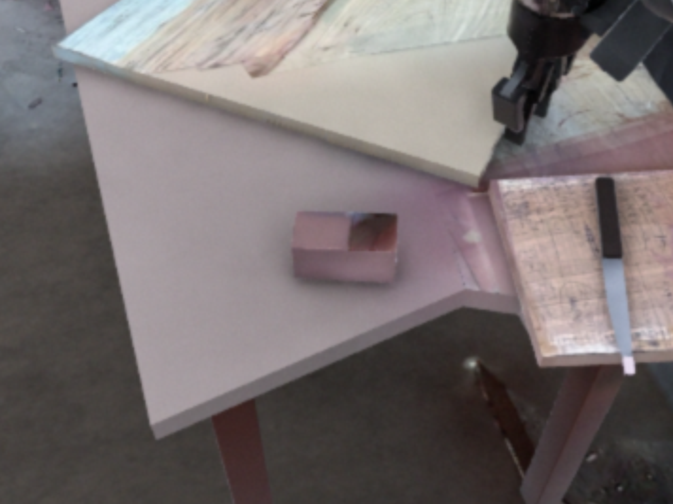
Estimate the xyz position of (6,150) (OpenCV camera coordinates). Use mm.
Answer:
(-770, -239, 2101)

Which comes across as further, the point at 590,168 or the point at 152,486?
the point at 152,486

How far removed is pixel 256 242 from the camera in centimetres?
89.4

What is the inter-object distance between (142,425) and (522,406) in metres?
0.701

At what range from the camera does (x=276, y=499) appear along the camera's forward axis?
159.6cm

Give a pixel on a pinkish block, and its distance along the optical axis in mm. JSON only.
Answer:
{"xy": [327, 257], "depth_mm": 836}

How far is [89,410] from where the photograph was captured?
5.579 feet

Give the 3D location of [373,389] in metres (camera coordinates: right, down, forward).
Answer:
(0.069, 0.259, 1.723)

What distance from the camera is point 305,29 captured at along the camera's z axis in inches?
41.34

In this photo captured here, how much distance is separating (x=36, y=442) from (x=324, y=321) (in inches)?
40.41

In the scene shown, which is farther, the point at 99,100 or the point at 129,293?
the point at 99,100

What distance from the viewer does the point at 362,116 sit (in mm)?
968

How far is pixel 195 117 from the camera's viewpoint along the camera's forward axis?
3.265 feet

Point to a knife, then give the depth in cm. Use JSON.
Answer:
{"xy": [624, 338], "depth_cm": 79.9}

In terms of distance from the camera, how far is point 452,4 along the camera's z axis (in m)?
1.071

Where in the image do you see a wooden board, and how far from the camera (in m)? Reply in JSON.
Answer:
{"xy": [564, 310], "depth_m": 0.823}

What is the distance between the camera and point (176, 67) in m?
1.016

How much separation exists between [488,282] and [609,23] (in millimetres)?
250

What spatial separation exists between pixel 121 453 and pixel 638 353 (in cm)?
110.4

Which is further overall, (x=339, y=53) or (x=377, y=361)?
(x=377, y=361)
